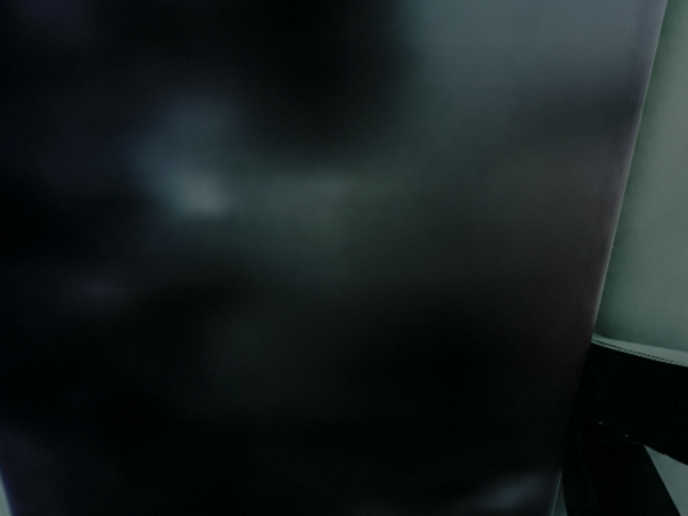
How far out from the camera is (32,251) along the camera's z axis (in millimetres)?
87

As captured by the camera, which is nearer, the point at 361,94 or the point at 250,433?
the point at 361,94

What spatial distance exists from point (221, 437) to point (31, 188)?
3.8cm

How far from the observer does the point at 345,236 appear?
0.09 m

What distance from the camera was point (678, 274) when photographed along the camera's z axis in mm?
102

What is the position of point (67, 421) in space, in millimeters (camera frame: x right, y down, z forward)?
(-34, 20, 99)

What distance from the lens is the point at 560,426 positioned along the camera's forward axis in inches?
3.98

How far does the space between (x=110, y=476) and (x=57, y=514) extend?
0.035 ft

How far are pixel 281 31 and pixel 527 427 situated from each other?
56 millimetres

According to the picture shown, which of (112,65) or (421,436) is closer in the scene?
(112,65)

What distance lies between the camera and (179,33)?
2.99 inches

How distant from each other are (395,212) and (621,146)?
0.92 inches

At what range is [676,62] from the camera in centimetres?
8.8

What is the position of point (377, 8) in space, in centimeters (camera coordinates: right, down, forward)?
(0.3, -2.3, 7.5)

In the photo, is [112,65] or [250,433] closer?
[112,65]

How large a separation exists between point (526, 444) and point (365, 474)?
2.1cm

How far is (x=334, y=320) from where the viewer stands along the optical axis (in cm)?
9.2

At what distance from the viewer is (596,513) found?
92mm

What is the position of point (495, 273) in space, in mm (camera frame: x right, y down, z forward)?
(17, 2, 89)

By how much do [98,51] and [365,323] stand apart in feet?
0.13

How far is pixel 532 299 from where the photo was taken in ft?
0.30
